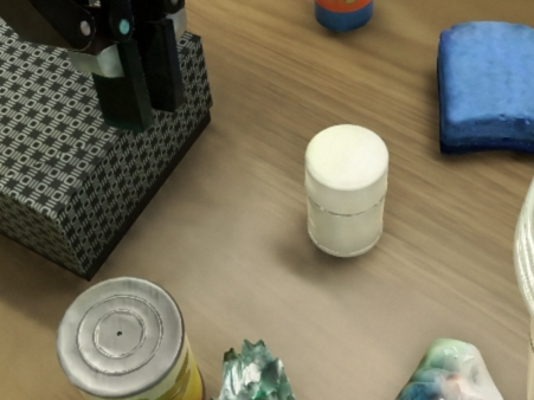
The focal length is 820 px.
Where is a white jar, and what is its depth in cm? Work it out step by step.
Position in the image: (365, 225)
Endpoints: (307, 222), (382, 221)
Size in pixels = sqrt((382 - 307)**2 + (222 - 221)**2) = 75 px
Actual size ~ 3.2 cm
Distance from the camera = focal length * actual size / size in pixels = 820 * 3.2 / 75 = 35.0 cm
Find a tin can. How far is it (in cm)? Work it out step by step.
Position in the image: (103, 336)
Endpoints: (79, 390), (186, 338)
Size in pixels = sqrt((186 - 79)**2 + (390 - 338)**2) = 119 px
Actual size ~ 4.1 cm
Distance from the camera = focal length * actual size / size in pixels = 820 * 4.1 / 119 = 28.3 cm
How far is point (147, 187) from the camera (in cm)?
38.7
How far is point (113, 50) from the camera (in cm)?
29.3
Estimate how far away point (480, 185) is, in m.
0.380
